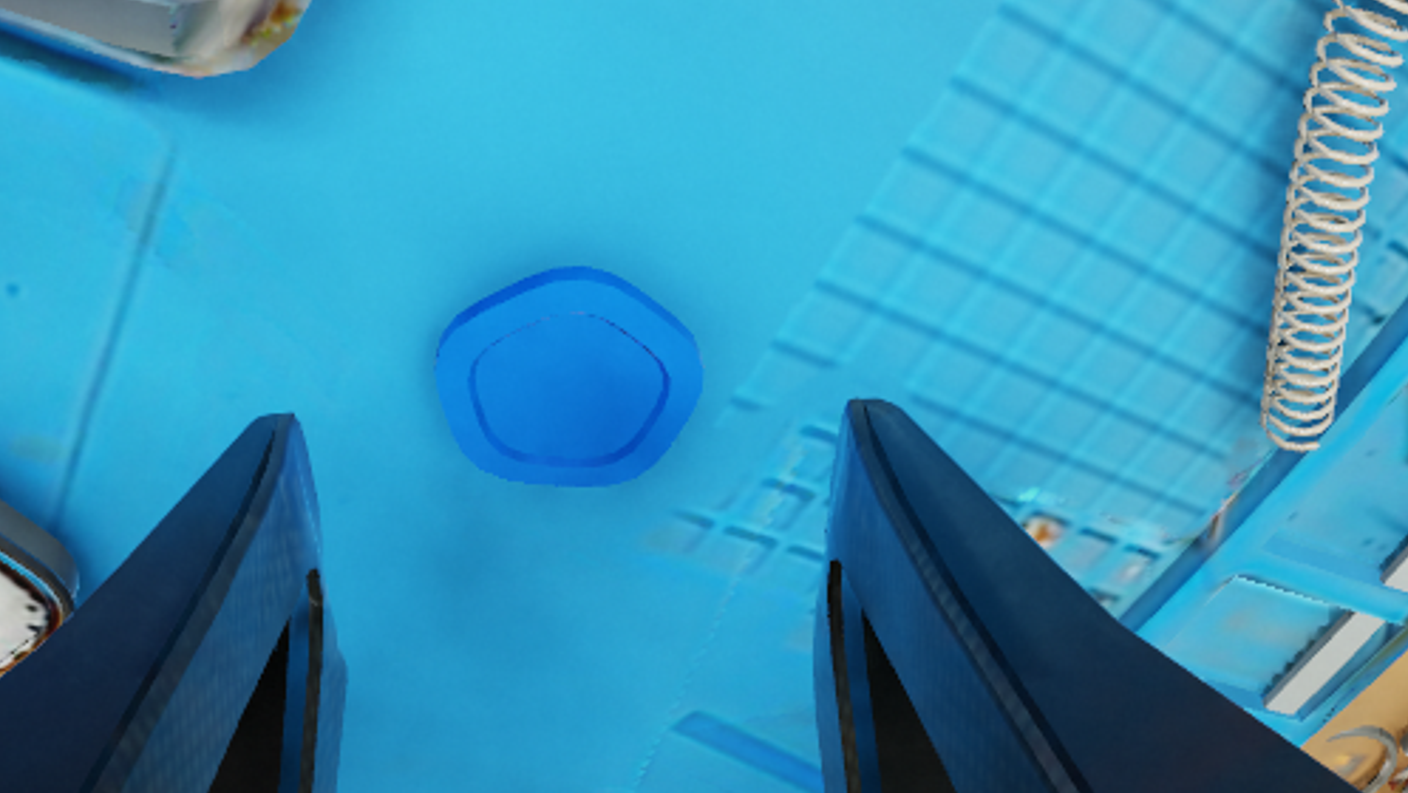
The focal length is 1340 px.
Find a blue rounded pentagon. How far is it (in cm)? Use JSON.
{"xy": [548, 366], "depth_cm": 12.9}
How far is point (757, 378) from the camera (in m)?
0.13
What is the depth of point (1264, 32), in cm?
11.3
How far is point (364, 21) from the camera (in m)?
0.11
